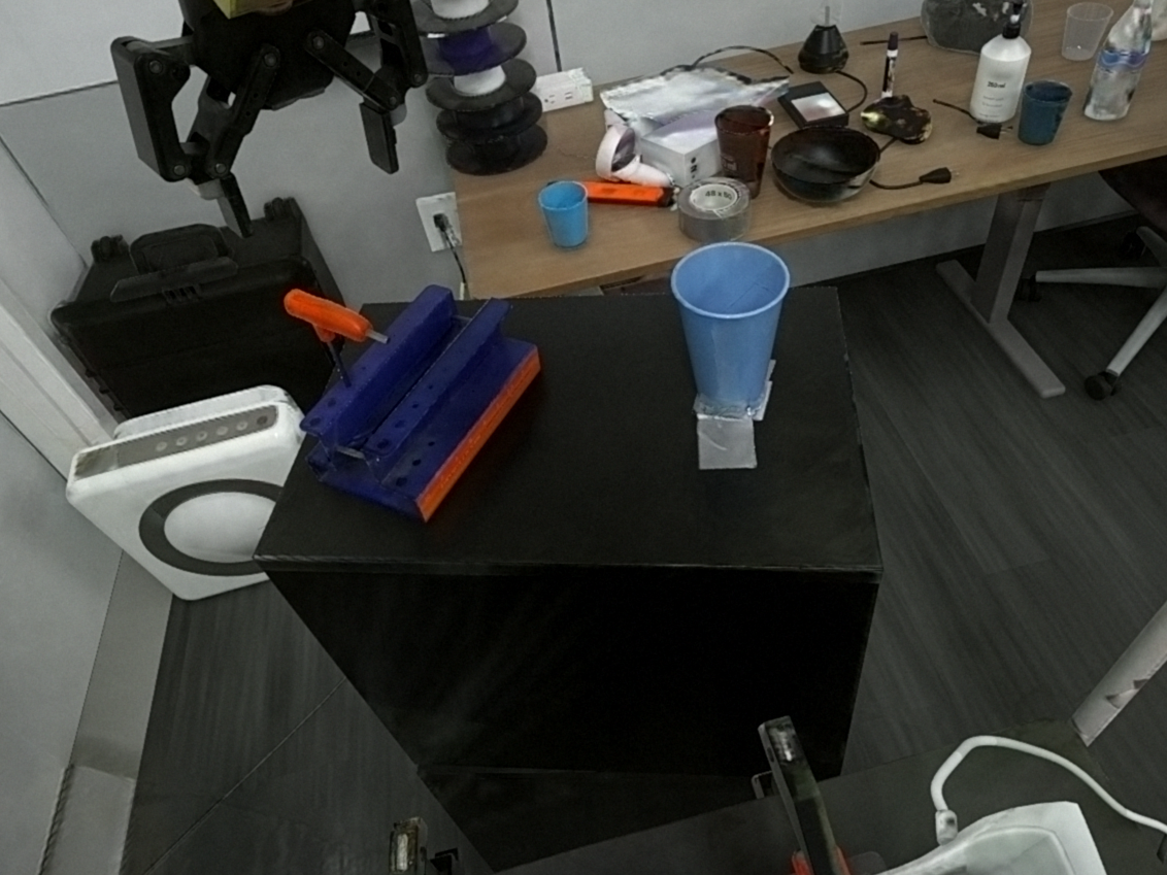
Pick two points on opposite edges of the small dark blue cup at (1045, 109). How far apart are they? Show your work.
Physical size ≈ 10.3 cm
Edges: (1041, 145), (1049, 80)
Size in the image = √((1049 − 1041)² + (145 − 80)²) = 65 px
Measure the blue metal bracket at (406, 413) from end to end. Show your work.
Physical size ≈ 21.2 cm
Edges: (348, 492), (493, 297)
Size in the image = √((493 − 348)² + (492 − 297)²) = 243 px
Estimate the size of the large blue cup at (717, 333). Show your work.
Physical size ≈ 12.9 cm
Edges: (703, 392), (739, 242)
Size in the image = √((739 − 703)² + (392 − 242)²) = 154 px
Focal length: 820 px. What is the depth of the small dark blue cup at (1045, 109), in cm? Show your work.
Depth = focal length × physical size ÷ size in the image = 820 × 10.3 ÷ 65 = 129.9 cm
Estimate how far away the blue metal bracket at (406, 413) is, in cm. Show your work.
Depth = focal length × physical size ÷ size in the image = 820 × 21.2 ÷ 243 = 71.5 cm
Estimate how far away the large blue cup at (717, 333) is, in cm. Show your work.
Depth = focal length × physical size ÷ size in the image = 820 × 12.9 ÷ 154 = 68.7 cm
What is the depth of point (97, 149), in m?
1.64
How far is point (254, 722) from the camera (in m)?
1.60
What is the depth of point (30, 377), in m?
1.56
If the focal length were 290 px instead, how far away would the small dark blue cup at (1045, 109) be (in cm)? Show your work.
Depth = focal length × physical size ÷ size in the image = 290 × 10.3 ÷ 65 = 46.0 cm
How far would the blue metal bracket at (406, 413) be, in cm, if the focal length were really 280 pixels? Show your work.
Depth = focal length × physical size ÷ size in the image = 280 × 21.2 ÷ 243 = 24.4 cm
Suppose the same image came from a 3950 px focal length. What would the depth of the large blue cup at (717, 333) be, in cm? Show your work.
Depth = focal length × physical size ÷ size in the image = 3950 × 12.9 ÷ 154 = 330.9 cm
